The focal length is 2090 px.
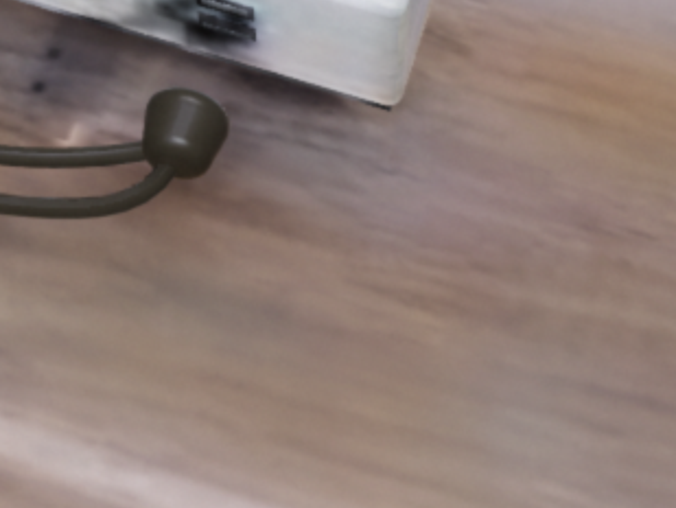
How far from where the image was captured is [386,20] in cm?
43.9

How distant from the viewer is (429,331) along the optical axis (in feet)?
1.50

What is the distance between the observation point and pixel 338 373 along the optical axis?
453 millimetres

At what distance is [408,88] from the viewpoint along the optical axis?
1.575 feet

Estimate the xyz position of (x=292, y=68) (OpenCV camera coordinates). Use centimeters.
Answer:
(-1.0, -4.2, 47.0)

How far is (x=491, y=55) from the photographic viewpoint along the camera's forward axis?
19.06 inches

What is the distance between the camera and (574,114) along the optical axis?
1.572 ft

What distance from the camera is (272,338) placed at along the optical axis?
1.495 feet

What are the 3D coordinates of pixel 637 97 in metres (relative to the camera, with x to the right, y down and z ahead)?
(0.068, -0.036, 0.482)

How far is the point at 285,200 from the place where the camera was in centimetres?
46.8

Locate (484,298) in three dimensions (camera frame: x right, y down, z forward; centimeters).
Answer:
(3.2, 1.0, 46.1)

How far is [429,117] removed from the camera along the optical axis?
1.567 feet
